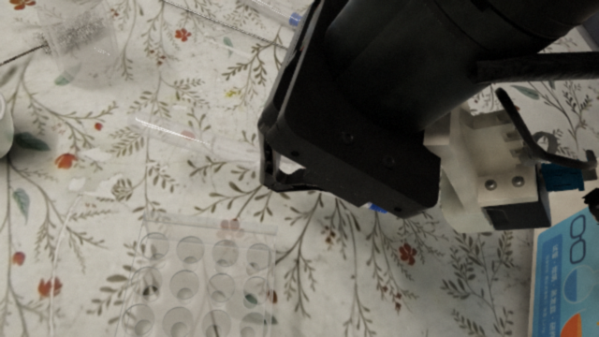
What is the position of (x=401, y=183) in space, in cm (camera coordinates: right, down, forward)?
(3.6, 0.5, 14.2)

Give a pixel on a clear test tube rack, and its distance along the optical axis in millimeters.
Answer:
(170,233), 222 millimeters

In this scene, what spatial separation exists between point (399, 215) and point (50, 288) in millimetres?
198

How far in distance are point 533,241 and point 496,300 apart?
66mm

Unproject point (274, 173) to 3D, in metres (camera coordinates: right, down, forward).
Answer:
(-0.013, 0.003, 0.214)

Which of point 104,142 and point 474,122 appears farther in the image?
point 104,142

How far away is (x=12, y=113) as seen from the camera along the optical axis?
27.2cm

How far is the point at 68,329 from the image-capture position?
0.716ft

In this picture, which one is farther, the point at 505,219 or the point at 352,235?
the point at 352,235

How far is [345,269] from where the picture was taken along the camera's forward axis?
0.273 m

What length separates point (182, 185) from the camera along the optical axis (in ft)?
0.902

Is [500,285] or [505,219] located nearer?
[505,219]

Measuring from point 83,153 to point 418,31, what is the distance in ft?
0.779

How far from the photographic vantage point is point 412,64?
4.90 inches

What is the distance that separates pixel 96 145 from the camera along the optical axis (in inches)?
10.82

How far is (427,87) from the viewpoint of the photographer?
129 millimetres

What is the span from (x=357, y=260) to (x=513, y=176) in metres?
0.124

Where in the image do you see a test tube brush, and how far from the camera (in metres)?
(30, 51), 0.292 metres

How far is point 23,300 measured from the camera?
8.66 inches
